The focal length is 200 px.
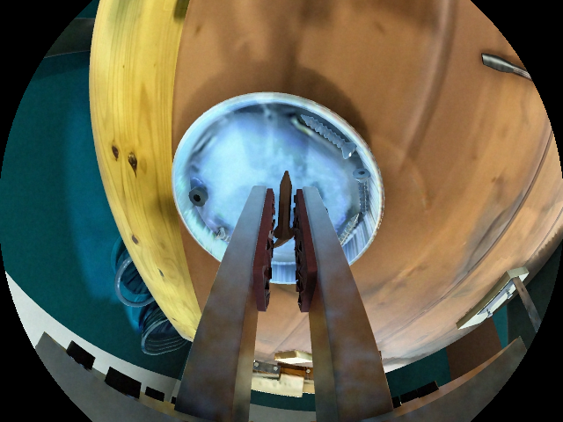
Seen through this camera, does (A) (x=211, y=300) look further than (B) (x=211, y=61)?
No

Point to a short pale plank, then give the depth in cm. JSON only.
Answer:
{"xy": [475, 316], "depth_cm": 12.6}

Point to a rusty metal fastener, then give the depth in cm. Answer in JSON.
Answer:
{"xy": [285, 192], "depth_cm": 6.8}

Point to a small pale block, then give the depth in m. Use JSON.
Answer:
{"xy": [281, 357], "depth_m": 0.241}

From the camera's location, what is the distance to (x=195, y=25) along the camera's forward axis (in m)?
0.051

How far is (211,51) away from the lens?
0.058 m

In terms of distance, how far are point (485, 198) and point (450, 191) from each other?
0.032 meters

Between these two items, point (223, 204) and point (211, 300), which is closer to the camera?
point (211, 300)

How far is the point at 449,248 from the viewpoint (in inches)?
3.68

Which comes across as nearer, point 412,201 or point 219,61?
point 219,61

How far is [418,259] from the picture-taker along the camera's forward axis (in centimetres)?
10.2

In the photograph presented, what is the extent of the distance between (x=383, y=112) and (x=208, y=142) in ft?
0.249

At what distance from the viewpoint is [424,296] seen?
12.5 cm

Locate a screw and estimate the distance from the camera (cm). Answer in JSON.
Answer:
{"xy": [345, 146], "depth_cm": 6.5}

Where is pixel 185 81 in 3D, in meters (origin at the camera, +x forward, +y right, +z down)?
(0.067, -0.043, -0.058)

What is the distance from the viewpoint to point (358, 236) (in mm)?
91

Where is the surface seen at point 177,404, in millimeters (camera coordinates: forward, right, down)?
(13, -13, 24)

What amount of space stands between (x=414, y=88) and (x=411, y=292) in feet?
0.466

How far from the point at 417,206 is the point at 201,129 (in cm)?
10.7

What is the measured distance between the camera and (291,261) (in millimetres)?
115

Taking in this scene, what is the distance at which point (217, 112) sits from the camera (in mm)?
63
